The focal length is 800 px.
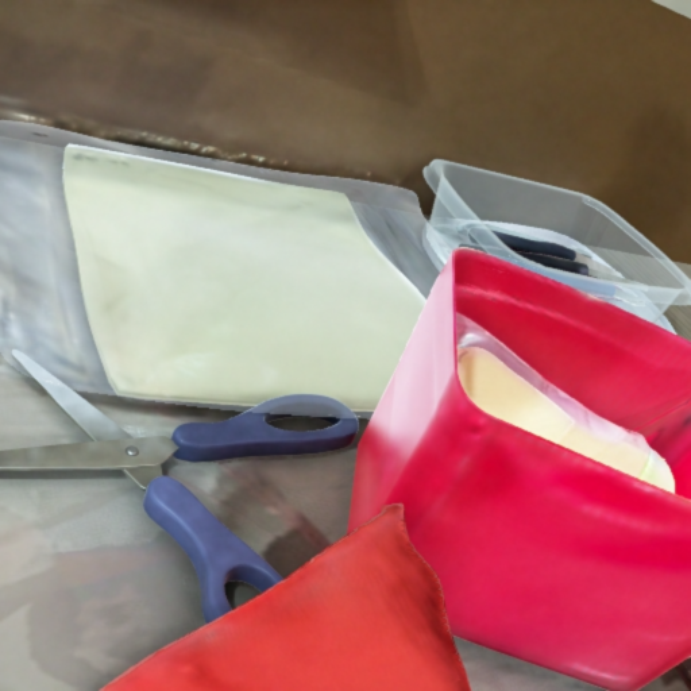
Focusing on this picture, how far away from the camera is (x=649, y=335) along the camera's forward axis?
0.361m

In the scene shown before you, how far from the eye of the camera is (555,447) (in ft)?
0.832

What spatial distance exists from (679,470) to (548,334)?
0.304ft

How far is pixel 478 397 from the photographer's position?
0.349m

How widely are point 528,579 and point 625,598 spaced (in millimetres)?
38

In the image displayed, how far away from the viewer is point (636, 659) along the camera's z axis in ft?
1.052

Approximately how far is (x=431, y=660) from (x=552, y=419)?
152 mm

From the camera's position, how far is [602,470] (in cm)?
25.6

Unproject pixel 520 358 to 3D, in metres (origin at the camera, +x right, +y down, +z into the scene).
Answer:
(0.081, 0.006, 0.369)

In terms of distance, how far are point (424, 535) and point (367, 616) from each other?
0.043 meters

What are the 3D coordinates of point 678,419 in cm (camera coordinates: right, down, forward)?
(15.9, 3.5, 38.1)

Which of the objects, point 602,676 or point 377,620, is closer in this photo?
point 377,620

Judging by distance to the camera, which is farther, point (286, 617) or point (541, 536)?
point (541, 536)

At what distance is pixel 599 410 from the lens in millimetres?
380

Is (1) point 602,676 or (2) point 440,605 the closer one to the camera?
(2) point 440,605

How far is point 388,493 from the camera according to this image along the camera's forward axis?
0.297 meters

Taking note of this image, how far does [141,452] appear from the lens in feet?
1.060
